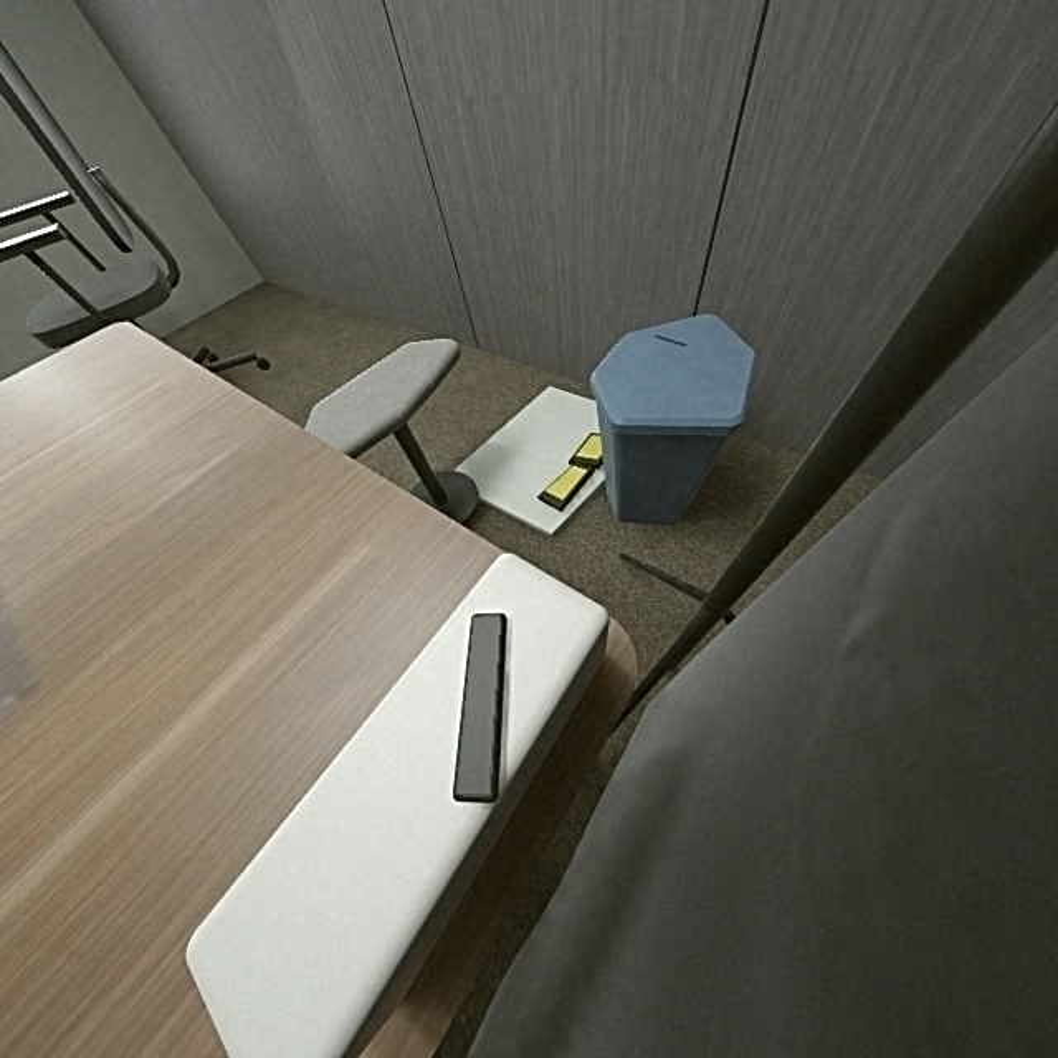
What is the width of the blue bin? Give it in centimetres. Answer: about 30.7 cm
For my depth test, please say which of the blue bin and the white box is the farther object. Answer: the blue bin
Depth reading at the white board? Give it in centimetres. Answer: about 119.5 cm
